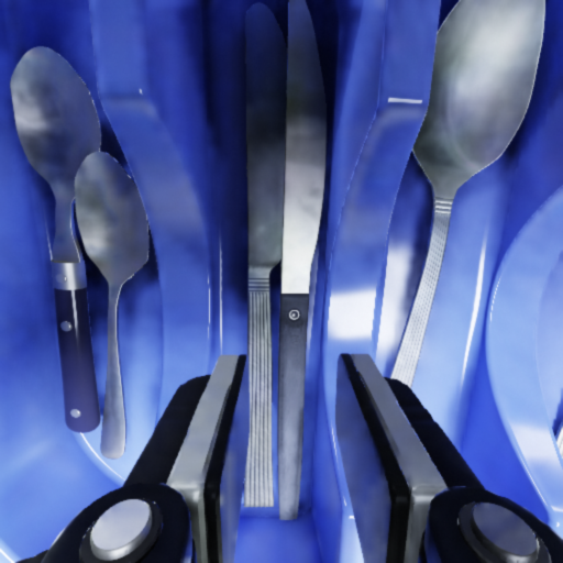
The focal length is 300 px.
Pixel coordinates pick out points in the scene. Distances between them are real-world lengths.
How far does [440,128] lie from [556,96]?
33mm

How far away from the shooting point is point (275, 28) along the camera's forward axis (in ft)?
0.332

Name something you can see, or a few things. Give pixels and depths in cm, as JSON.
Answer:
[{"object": "spoon", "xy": [53, 143], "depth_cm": 11.2}, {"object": "ribbed knife", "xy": [268, 163], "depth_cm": 11.0}, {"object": "steel teaspoon", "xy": [113, 208], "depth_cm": 11.4}]

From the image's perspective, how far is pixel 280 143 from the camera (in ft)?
0.358

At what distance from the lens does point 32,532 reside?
0.368 feet

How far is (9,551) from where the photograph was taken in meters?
0.105

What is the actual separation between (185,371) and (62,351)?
51 millimetres

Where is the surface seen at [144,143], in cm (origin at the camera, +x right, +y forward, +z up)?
(-3.9, 8.4, 3.9)

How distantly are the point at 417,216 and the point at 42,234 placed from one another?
0.494 ft

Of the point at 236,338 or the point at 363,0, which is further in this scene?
the point at 236,338

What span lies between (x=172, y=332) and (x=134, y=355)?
25 mm

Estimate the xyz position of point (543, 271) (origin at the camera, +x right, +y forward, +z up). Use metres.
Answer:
(0.103, 0.118, 0.004)

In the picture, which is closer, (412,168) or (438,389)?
(412,168)

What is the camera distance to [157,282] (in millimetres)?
126

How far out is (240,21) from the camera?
0.344 ft

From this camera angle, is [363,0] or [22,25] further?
[22,25]

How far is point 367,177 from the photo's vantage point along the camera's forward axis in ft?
0.299

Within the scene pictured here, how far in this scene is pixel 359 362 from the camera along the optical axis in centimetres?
6.4
